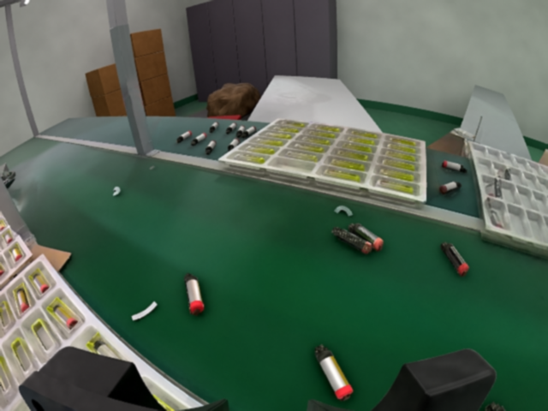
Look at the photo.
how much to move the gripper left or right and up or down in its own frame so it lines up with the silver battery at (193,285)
The sideways and vertical offset from the gripper's axis to the silver battery at (193,285) is 9.9 cm to the left and 2.5 cm down.
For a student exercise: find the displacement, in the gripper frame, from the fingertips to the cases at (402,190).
About 25.3 cm to the right, 8.7 cm up and 36.1 cm forward.
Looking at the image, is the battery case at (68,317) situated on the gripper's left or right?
Left, as far as I can tell.
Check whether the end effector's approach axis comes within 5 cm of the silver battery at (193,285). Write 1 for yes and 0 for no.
0
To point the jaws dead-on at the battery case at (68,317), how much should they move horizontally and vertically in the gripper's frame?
The sideways and vertical offset from the gripper's axis to the battery case at (68,317) is 27.4 cm to the left and 6.0 cm down.
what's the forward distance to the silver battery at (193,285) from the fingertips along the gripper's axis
Estimated 21.3 cm.
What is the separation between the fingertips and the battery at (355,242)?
That's about 29.6 cm.
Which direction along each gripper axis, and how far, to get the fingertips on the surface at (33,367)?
In the end effector's own frame, reaching the surface at (33,367) takes a move of 30.1 cm to the left, 10.4 cm down and 6.8 cm forward.
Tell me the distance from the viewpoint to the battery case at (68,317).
Its depth is about 27.1 cm.
